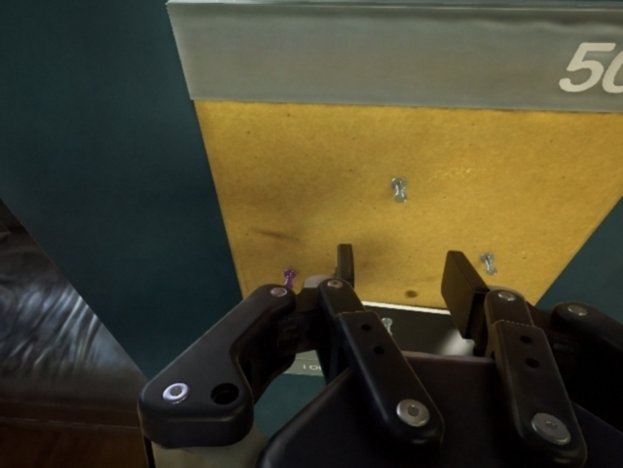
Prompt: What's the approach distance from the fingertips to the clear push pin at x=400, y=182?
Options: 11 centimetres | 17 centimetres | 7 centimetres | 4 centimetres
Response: 4 centimetres

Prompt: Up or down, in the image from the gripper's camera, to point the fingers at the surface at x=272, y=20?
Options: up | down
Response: up

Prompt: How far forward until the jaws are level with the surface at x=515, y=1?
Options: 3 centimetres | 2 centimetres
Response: 2 centimetres

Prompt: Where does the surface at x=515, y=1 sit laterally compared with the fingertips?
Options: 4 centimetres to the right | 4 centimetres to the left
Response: 4 centimetres to the right

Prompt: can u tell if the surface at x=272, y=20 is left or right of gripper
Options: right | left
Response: left

